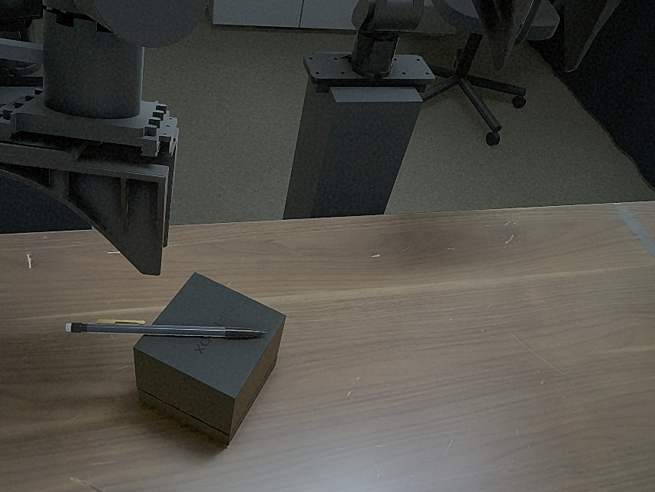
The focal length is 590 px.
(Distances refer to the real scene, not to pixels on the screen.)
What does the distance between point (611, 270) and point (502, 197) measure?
154.1cm

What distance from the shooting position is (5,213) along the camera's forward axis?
0.852 meters

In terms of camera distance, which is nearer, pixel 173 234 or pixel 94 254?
pixel 94 254

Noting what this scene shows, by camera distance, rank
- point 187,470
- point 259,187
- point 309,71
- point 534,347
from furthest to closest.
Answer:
point 259,187, point 309,71, point 534,347, point 187,470

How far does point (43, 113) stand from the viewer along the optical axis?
1.083 feet

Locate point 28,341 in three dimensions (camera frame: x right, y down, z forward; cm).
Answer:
(-26.5, 8.4, 51.3)

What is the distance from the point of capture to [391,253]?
671mm

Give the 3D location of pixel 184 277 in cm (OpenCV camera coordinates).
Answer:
(-14.5, 3.1, 59.3)

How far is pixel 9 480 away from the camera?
1.422 feet

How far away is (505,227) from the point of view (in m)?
0.738

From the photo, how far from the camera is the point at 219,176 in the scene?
6.590ft

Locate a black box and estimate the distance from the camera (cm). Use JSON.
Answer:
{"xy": [190, 364], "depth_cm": 43.9}

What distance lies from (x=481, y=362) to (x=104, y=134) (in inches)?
16.47

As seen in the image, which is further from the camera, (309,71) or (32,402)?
(309,71)

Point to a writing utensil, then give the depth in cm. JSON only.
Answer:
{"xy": [99, 327], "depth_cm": 43.8}

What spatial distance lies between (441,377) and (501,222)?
255mm

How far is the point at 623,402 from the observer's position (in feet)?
1.935

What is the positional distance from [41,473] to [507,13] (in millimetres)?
531

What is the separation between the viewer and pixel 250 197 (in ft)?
6.446
